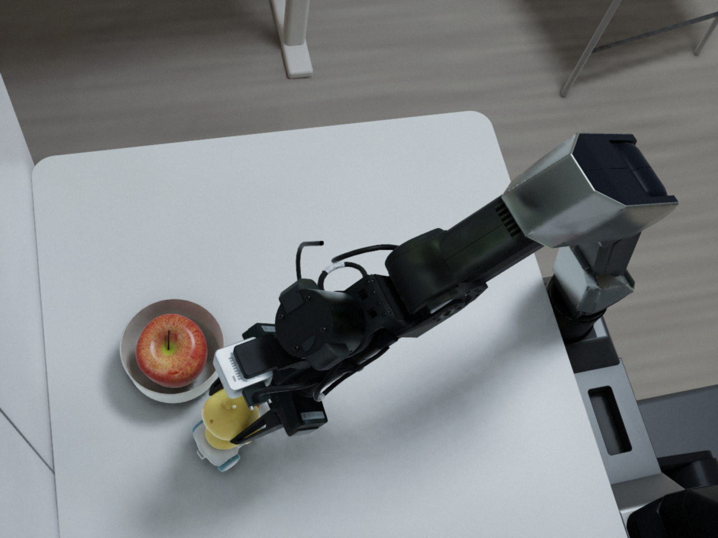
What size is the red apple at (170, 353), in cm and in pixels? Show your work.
Real span ≈ 7.5 cm
Endpoints: (156, 382), (188, 318)
Span in pixels = √((188 − 156)² + (382 − 318)²) = 72 px
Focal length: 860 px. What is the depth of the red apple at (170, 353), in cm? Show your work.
Distance = focal length × real span ÷ span in pixels = 860 × 7.5 ÷ 72 = 89.6 cm
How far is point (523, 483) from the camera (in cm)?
96.8
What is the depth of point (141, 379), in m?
0.954
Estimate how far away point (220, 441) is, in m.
0.880
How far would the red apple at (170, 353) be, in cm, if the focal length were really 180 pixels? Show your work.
Distance = focal length × real span ÷ span in pixels = 180 × 7.5 ÷ 72 = 18.8 cm
